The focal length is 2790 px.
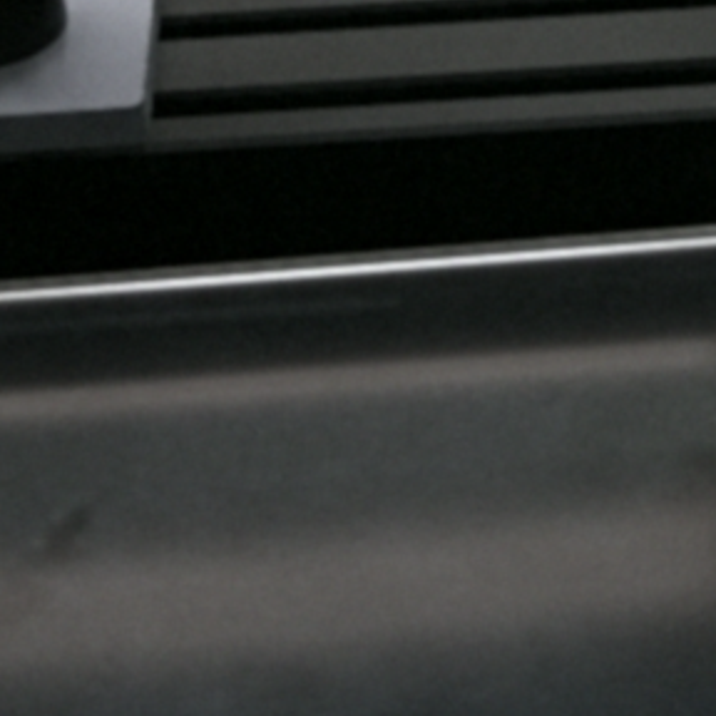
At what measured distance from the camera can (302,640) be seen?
0.963ft

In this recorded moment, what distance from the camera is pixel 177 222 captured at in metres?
0.374

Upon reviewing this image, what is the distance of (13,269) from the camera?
14.92 inches

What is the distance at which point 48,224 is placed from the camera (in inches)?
14.74

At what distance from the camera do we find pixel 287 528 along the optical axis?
308 millimetres

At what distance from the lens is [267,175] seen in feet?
1.213

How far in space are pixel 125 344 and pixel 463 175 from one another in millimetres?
58

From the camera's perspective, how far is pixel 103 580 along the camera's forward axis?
304 millimetres

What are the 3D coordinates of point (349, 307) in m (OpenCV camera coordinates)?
(-0.001, -0.006, 0.338)

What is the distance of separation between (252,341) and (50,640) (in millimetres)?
54

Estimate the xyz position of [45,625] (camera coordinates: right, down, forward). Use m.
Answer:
(-0.033, 0.028, 0.299)

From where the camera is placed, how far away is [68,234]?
0.375 metres

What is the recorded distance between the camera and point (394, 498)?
1.017 ft

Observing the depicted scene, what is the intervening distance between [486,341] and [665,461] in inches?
1.23

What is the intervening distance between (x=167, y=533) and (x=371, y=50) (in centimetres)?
9.8

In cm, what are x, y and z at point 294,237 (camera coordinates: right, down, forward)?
(-0.9, -1.6, 37.6)

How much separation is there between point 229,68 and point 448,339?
0.067m
